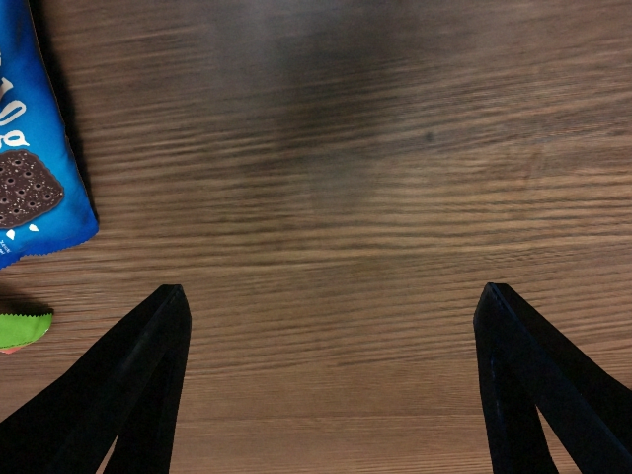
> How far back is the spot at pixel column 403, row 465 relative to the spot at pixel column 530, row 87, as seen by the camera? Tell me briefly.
32.1 centimeters, approximately.
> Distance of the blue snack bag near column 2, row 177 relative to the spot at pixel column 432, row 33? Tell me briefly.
Approximately 18.2 centimeters.
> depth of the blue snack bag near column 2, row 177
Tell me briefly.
The camera is 20.9 centimeters from the blue snack bag near column 2, row 177.
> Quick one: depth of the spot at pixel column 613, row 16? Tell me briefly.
About 18.6 centimeters from the camera.
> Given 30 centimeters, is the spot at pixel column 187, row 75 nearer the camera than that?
yep
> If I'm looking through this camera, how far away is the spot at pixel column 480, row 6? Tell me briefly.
18.5 centimeters.
